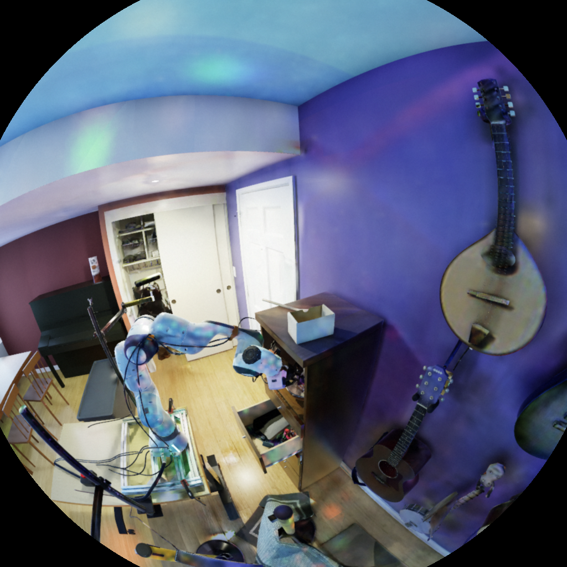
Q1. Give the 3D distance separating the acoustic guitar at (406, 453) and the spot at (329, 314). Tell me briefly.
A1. Best guess: 72 centimetres.

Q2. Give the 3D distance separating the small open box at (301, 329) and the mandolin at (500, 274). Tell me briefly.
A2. Best guess: 61 centimetres.

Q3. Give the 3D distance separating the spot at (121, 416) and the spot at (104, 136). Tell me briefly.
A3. Best guess: 217 centimetres.

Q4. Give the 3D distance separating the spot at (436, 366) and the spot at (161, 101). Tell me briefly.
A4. Best guess: 147 centimetres.

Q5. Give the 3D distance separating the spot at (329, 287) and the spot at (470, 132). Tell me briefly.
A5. Best guess: 95 centimetres.

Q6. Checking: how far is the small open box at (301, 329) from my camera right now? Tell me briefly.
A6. Maybe 69 centimetres.

